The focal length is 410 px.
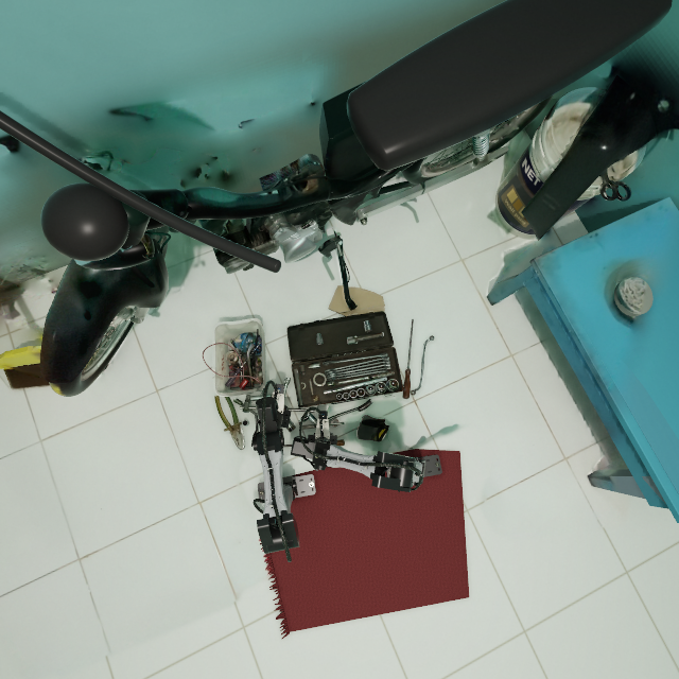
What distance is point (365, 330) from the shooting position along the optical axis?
5.097 feet

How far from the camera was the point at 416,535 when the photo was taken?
1444mm

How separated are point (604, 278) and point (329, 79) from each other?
106.9cm

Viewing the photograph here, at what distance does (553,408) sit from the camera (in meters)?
1.571

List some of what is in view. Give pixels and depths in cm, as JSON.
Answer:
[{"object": "open toolbox", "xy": [305, 341], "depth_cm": 155.0}, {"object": "black motorcycle", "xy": [516, 77], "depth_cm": 88.4}]

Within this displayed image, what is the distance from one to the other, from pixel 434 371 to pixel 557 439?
0.526 meters

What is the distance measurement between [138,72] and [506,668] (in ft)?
6.889

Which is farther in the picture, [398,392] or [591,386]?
[398,392]

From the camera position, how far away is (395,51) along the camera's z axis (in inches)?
51.61

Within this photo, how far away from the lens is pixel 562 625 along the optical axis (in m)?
1.414

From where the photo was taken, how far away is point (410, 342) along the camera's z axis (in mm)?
1589

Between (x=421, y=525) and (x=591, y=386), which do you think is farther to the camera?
(x=421, y=525)

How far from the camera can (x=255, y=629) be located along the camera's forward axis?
4.477 feet

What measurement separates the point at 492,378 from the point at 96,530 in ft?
5.017

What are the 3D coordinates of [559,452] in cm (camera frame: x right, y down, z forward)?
(82.9, 42.5, 153.7)

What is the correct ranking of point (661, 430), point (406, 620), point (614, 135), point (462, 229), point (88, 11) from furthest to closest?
point (462, 229) > point (406, 620) > point (614, 135) > point (661, 430) > point (88, 11)

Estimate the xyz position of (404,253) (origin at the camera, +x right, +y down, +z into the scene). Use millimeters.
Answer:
(268, -355, 1675)

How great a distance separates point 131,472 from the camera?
1447 millimetres
